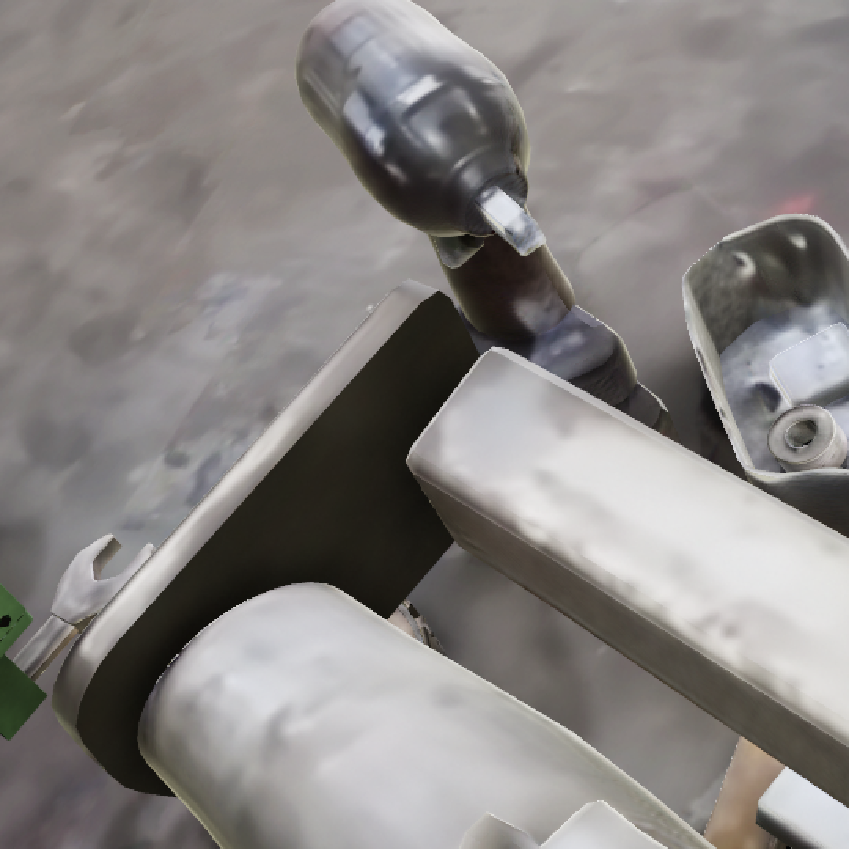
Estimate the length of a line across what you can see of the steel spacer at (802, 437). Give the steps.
Actual size ≈ 3.6 cm
Edge pixels: (767, 441), (844, 433)
Size in pixels = √((844 − 767)² + (441 − 433)²) = 77 px
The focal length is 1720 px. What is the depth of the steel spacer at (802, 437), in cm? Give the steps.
Distance from the camera = focal length × actual size / size in pixels = 1720 × 3.6 / 77 = 80.4 cm
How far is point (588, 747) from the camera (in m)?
0.281
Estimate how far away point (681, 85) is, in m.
1.039
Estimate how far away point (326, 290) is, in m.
1.023
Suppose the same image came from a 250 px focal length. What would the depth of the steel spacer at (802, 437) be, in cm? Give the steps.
Distance from the camera = focal length × actual size / size in pixels = 250 × 3.6 / 77 = 11.7 cm
